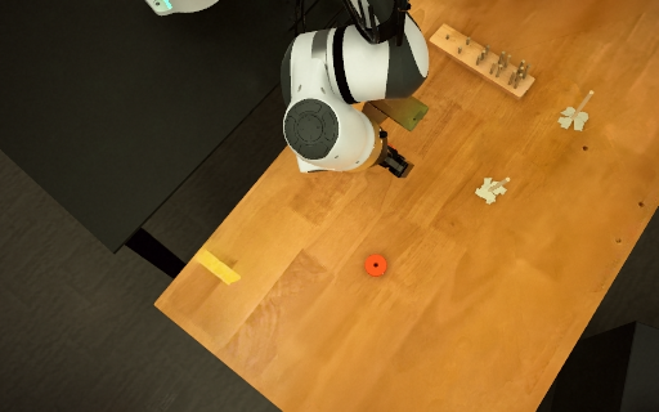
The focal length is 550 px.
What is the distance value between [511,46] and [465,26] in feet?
0.329

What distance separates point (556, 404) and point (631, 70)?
86.3 centimetres

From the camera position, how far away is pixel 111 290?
1669 millimetres

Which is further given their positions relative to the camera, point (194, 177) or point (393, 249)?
point (194, 177)

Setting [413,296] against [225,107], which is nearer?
[413,296]

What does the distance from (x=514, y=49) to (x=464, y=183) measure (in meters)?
0.305

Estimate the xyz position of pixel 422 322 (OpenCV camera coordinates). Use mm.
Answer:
(153, 191, 909)

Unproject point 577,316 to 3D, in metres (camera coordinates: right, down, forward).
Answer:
(0.401, 0.178, 0.897)

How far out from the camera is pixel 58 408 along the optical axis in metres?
1.557

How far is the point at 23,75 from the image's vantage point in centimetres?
114.0

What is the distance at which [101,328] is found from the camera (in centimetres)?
163.0

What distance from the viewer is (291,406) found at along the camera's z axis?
0.877 m

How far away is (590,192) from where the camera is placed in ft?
3.179

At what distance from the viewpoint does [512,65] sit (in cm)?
105.6

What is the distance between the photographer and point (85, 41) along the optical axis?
115.9 centimetres

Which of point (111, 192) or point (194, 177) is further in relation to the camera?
point (194, 177)

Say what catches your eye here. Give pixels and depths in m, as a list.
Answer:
- wooden peg board (476, 61): 1.051 m

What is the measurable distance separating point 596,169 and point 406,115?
422 millimetres
